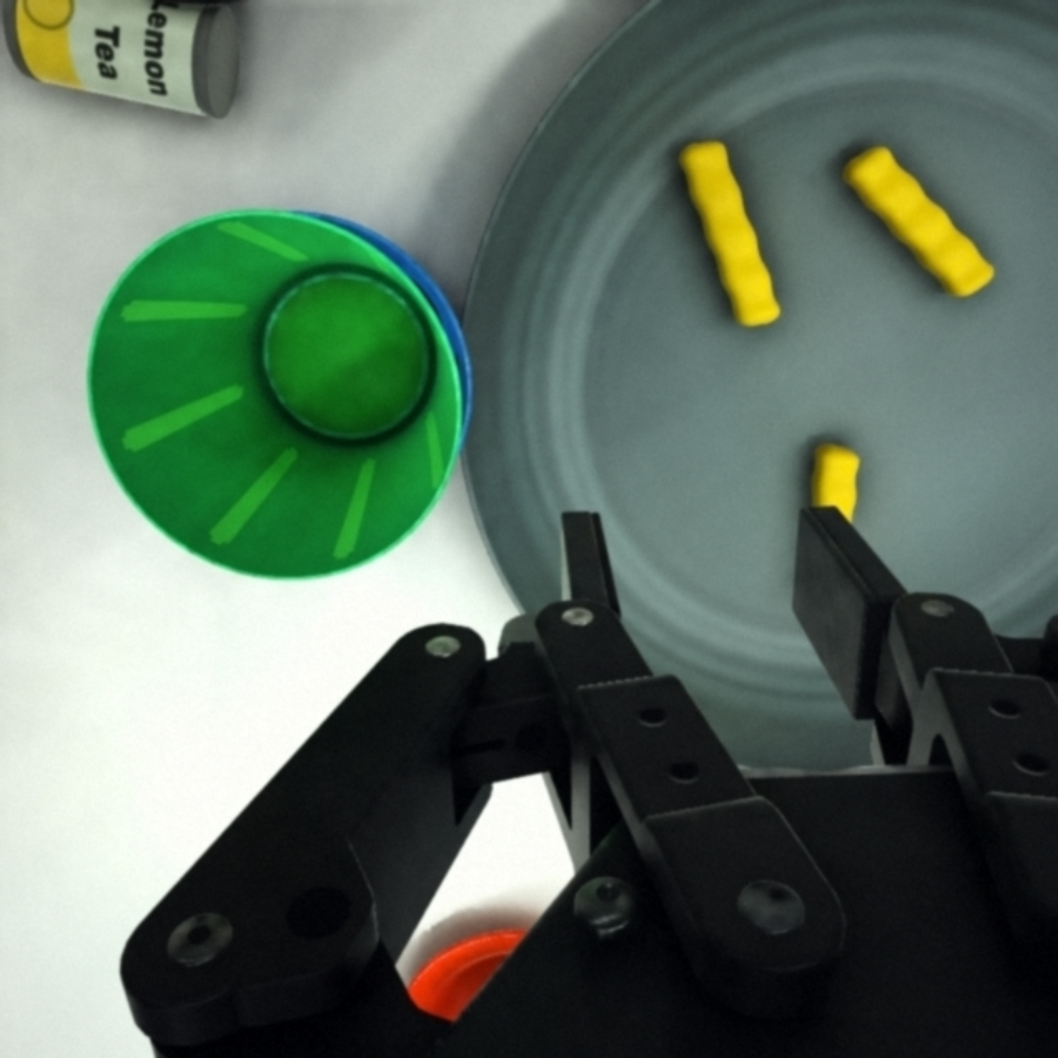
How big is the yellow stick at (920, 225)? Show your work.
Actual size ≈ 5.3 cm
Edge pixels: (858, 157), (979, 289)
Apparent size = √((979 - 858)² + (289 - 157)²) = 179 px
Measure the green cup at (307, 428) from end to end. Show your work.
Actual size ≈ 8.1 cm
Edge pixels: (137, 257), (411, 532)
Apparent size = √((411 - 137)² + (532 - 257)²) = 388 px
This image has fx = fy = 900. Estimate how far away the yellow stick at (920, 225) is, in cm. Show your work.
Distance = focal length · actual size / apparent size = 900 · 5.3 / 179 = 26.6 cm
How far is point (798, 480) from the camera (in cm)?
29.5
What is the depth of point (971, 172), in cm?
26.5
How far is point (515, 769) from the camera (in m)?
0.123
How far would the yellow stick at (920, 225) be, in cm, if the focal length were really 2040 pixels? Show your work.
Distance = focal length · actual size / apparent size = 2040 · 5.3 / 179 = 60.4 cm
